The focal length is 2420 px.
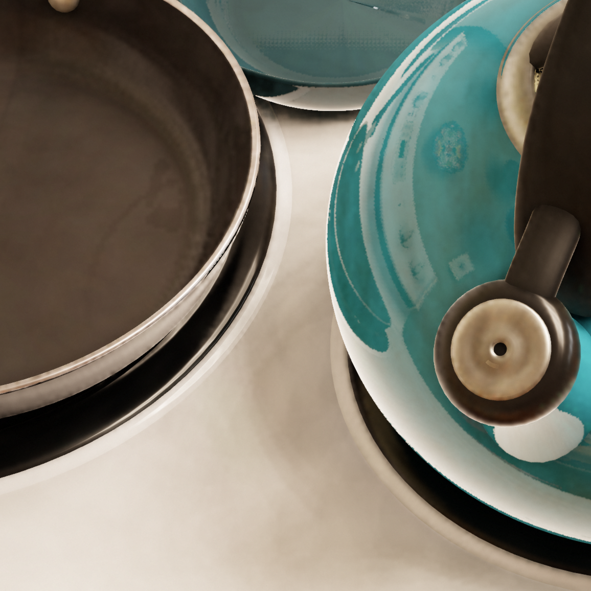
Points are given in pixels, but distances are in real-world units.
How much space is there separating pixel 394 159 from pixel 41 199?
0.565ft

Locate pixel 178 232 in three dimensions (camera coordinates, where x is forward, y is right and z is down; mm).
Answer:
(821, -40, -21)

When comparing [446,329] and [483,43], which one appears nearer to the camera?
[446,329]

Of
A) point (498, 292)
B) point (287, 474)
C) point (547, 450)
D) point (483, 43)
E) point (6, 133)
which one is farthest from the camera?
point (6, 133)

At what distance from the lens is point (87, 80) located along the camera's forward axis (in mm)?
872

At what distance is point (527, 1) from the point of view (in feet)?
2.383

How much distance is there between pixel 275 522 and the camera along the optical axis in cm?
75.8

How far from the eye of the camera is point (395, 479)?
764mm

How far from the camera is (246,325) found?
81.0cm

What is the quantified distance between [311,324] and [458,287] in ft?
0.447

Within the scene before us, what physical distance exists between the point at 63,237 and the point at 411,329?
0.575 feet

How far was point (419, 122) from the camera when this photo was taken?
708 millimetres

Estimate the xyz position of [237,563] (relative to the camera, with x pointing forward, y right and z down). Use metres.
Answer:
(0.749, -0.018, 0.083)

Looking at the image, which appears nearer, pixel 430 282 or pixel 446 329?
pixel 446 329

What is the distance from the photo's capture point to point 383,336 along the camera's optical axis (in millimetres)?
701

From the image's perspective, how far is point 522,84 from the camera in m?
0.695

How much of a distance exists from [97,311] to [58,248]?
3.2cm

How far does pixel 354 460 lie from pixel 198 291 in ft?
0.240

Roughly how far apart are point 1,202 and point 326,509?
0.548 ft

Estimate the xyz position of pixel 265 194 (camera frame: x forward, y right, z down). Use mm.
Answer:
(844, -11, -35)

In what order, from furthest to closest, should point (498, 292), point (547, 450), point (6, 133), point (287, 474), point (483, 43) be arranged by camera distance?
point (6, 133), point (287, 474), point (483, 43), point (547, 450), point (498, 292)

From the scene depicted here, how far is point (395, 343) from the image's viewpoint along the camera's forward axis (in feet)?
2.288
